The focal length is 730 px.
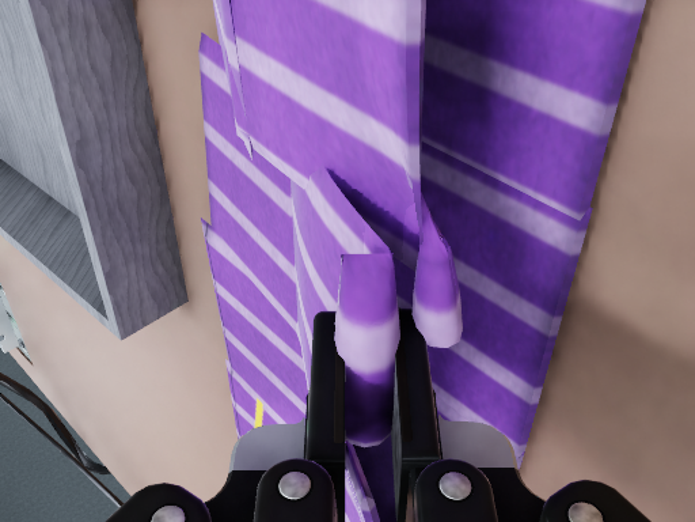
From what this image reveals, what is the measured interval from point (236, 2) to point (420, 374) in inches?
3.74

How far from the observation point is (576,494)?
109 mm

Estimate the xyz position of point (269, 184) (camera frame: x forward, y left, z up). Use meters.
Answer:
(0.224, 0.024, 0.024)

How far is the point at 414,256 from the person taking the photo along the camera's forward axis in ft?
0.505

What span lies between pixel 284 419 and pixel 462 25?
0.656ft

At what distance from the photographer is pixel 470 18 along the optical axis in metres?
0.159

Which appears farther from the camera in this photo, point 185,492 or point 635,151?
point 635,151

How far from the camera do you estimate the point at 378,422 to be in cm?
13.9

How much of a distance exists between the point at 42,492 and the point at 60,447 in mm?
1364

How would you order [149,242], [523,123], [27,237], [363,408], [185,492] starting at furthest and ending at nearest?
[27,237], [149,242], [523,123], [363,408], [185,492]

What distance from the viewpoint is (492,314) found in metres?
0.196

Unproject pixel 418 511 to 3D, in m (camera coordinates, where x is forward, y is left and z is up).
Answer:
(0.109, -0.011, -0.037)

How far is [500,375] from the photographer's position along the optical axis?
205 mm

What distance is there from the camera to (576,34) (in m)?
0.142

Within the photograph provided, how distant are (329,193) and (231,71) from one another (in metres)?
0.047

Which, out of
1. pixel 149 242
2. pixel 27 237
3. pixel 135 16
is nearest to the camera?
pixel 135 16

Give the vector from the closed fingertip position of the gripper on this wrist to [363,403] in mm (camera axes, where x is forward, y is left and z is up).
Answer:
(-18, 1, -9)

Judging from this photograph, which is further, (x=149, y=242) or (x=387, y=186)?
(x=149, y=242)

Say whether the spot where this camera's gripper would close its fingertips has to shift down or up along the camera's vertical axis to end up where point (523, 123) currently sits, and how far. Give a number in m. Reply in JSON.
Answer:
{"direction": "up", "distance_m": 0.048}

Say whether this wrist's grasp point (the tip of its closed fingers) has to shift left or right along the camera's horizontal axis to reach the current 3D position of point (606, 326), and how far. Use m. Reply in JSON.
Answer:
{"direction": "right", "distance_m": 0.058}

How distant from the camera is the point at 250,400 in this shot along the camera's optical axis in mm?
340

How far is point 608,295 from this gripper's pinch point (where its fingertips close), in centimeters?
6.0

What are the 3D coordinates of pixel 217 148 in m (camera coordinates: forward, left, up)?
(0.254, 0.045, 0.039)

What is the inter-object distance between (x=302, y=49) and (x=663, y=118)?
0.239ft

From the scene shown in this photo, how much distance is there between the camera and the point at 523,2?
14.8 centimetres

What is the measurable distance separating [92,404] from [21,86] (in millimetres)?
347

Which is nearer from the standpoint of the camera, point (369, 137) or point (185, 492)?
point (185, 492)
